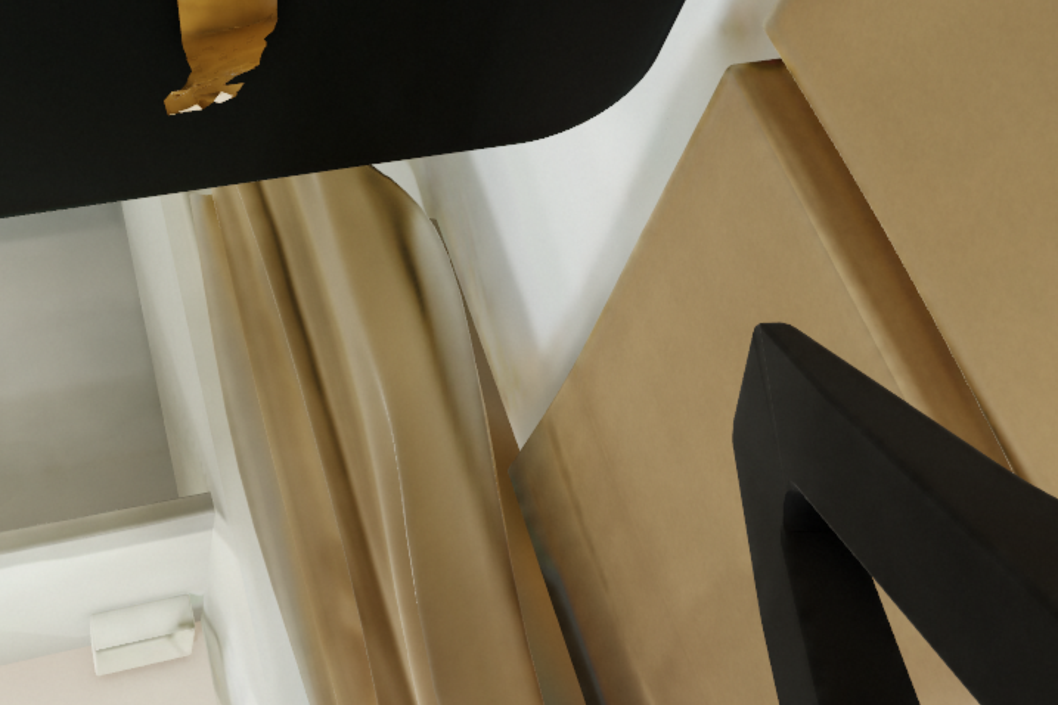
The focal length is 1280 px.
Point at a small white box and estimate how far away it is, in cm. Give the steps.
Location: (132, 643)
Opposite edges: (91, 645), (194, 623)
Apparent size = √((194 − 91)² + (645 − 623)²) = 105 px
Actual size ≈ 11.2 cm
Depth = focal length × actual size ÷ apparent size = 1280 × 11.2 ÷ 105 = 136.5 cm
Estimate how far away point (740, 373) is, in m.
0.555
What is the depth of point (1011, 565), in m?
0.071
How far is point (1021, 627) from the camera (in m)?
0.069
